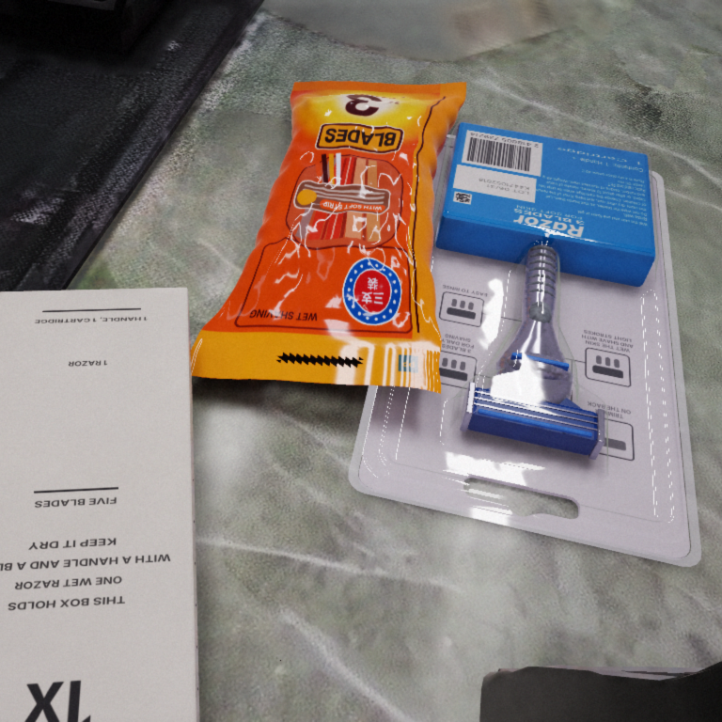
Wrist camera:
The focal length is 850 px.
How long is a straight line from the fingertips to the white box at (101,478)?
Approximately 4.1 in.
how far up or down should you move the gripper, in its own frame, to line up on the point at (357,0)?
Up by 3.2 in.
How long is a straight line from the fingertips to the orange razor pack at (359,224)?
Approximately 7.9 in.
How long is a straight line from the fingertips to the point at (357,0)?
Approximately 17.0 in.
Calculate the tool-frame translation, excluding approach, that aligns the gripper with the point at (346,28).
Right by 1.7 in; up by 2.6 in.
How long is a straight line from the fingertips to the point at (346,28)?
Approximately 15.7 in.
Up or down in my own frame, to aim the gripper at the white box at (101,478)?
Down.
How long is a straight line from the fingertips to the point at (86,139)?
Approximately 11.5 in.
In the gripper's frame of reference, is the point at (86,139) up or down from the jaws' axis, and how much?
Up by 1.0 in.
